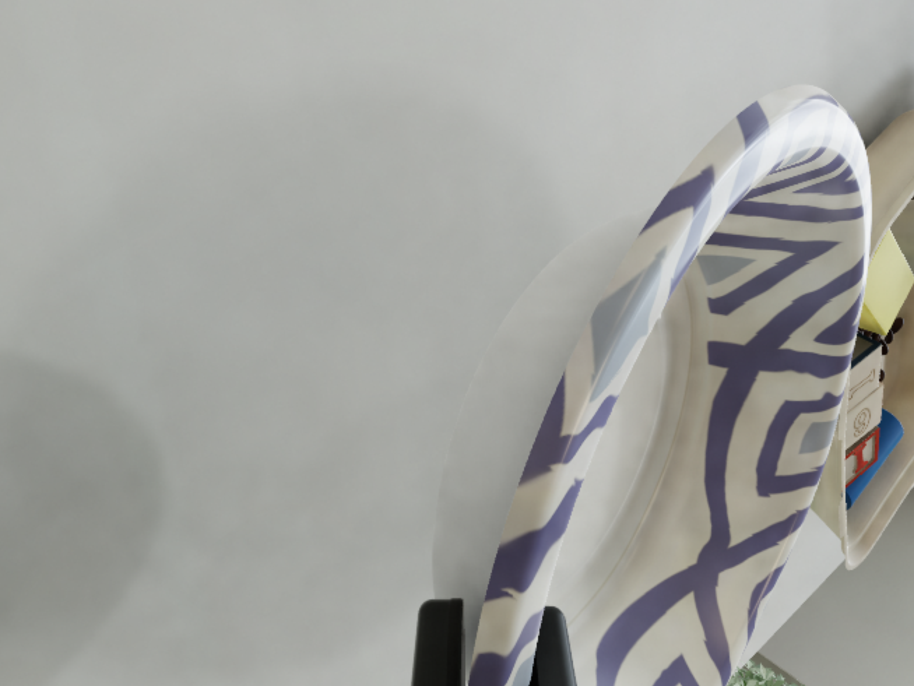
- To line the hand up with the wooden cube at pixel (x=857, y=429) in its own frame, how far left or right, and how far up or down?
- right: 18.0 cm / down: 11.4 cm
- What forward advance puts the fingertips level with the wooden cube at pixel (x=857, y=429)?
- 23.9 cm
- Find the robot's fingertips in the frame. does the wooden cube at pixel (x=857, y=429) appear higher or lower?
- higher
